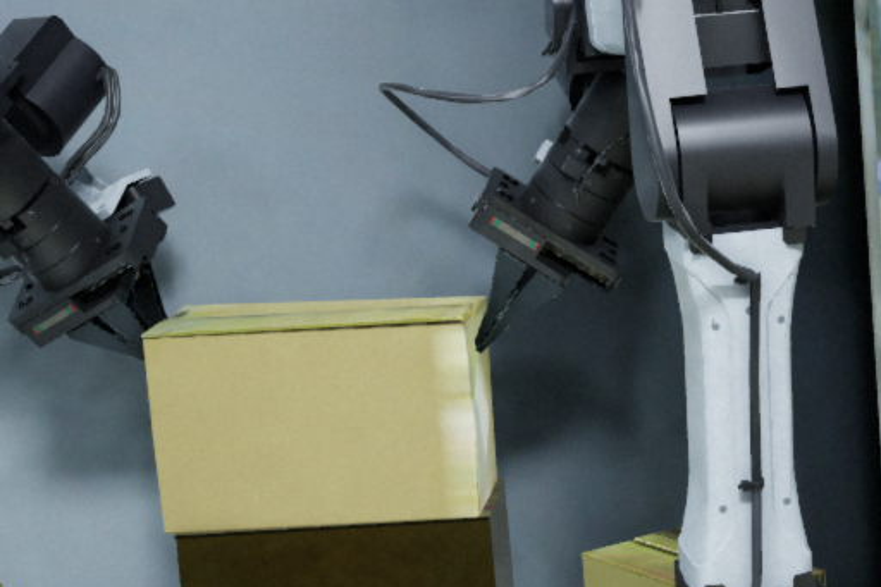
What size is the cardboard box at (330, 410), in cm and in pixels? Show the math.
Real size ≈ 21.7 cm
Endpoints: (151, 421), (491, 402)
Size in the image = sqrt((491 - 151)^2 + (421 - 402)^2) = 341 px
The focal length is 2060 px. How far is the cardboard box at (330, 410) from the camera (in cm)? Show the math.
Depth = focal length * real size / size in the image = 2060 * 21.7 / 341 = 131.1 cm
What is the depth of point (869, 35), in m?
1.402
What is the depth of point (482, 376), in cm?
135.1
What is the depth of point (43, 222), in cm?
126.4
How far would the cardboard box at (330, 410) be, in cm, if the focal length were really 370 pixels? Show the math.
Depth = focal length * real size / size in the image = 370 * 21.7 / 341 = 23.5 cm
